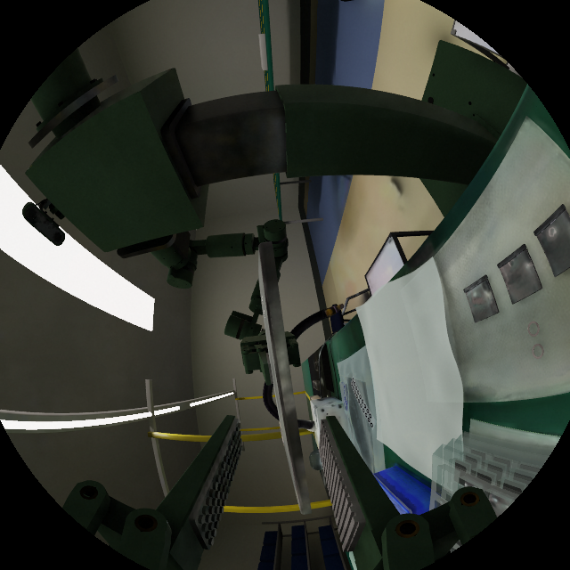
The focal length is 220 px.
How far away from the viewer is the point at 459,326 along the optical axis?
0.137 metres

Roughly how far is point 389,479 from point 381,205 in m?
1.759

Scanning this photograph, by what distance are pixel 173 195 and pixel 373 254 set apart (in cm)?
186.3

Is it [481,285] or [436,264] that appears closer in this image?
[481,285]

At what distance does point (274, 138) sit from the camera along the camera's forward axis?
0.279 m

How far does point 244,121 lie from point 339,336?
536 millimetres

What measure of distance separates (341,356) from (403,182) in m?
1.236

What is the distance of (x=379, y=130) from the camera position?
260 mm

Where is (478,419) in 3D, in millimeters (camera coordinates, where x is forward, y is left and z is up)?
(101, -157, -109)

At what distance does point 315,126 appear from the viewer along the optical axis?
25.6 centimetres

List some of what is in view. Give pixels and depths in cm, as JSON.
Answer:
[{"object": "small square plate", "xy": [476, 297], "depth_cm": 11.4}, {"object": "white rectangular sheet", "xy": [419, 337], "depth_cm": 19.0}, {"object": "black hose", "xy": [308, 321], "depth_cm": 64.7}, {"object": "gray tablet", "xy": [275, 336], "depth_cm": 11.3}]

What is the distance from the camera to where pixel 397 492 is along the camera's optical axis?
0.153 metres

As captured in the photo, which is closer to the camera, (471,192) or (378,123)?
(471,192)

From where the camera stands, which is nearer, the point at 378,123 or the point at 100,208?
the point at 378,123

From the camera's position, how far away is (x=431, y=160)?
0.309 meters

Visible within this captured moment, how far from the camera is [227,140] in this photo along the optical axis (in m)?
0.268

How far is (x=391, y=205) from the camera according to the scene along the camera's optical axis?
140.6cm

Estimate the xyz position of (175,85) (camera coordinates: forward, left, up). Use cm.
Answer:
(23.3, 19.4, 35.5)
